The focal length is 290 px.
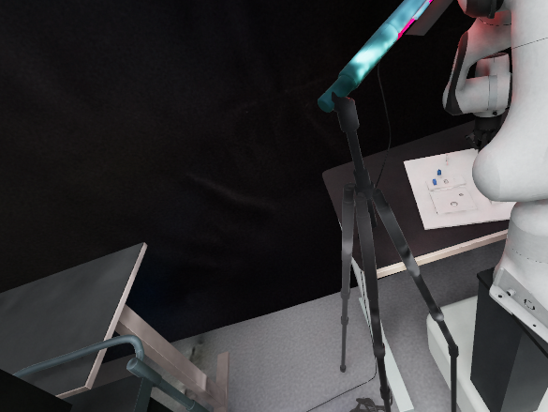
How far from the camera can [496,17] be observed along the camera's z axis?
53.0 centimetres

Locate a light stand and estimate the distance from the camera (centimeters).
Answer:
[362, 192], 64.8 centimeters

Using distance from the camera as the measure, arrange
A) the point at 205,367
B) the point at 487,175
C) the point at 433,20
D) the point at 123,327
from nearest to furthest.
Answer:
1. the point at 487,175
2. the point at 433,20
3. the point at 123,327
4. the point at 205,367

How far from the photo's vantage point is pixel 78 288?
1258mm

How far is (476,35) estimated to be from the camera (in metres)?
0.594

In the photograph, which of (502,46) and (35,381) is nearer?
(502,46)

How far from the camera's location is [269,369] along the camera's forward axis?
5.718 feet

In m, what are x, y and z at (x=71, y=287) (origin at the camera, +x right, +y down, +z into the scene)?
(-0.815, 0.326, 1.280)

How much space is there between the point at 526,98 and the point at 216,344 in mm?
2067

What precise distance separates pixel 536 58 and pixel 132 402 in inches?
43.74

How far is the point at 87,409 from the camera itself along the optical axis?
840 millimetres

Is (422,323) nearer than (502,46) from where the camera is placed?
No

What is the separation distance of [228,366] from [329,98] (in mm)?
1795

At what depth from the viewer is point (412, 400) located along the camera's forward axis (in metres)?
1.364

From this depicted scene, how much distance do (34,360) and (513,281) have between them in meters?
1.391

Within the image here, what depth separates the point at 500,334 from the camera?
0.703 m

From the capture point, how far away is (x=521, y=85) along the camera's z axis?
0.403 m

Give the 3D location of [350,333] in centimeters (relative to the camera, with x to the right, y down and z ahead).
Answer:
(46.5, 74.6, 170.9)
